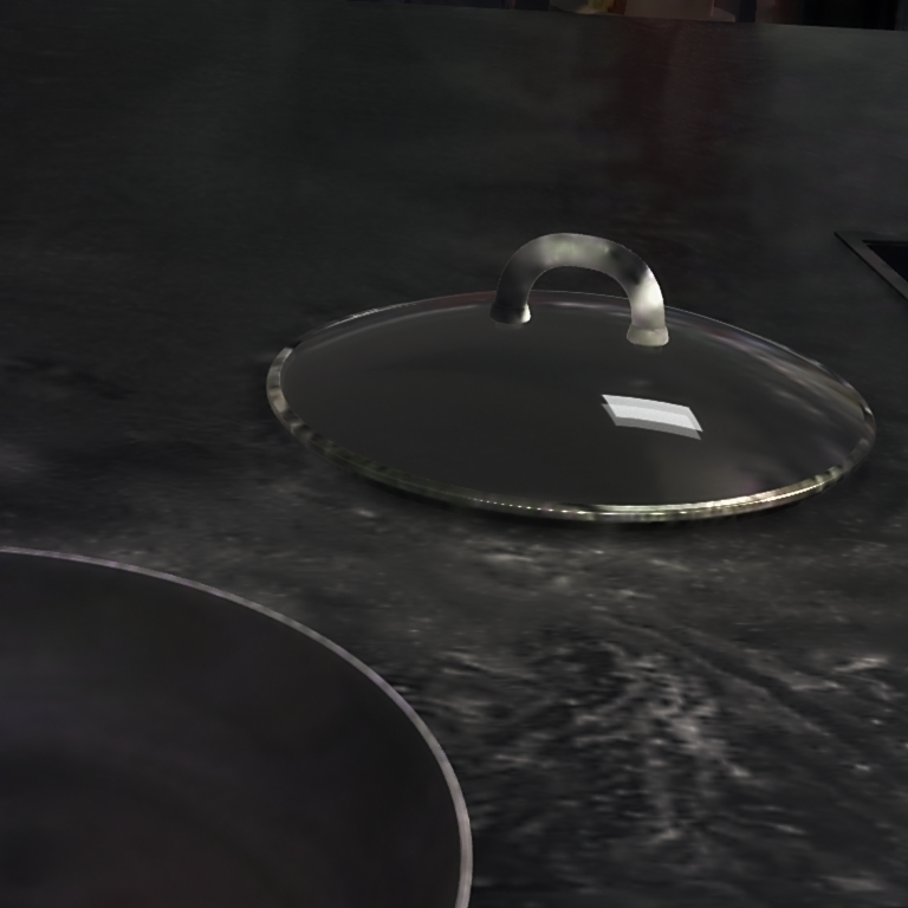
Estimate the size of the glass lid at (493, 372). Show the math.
Physical size ≈ 23.5 cm
Endpoints: (283, 349), (872, 415)
Size in pixels = √((872 − 283)² + (415 − 349)²) = 593 px
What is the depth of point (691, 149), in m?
1.186
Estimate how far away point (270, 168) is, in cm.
104.9
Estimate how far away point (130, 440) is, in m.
0.669
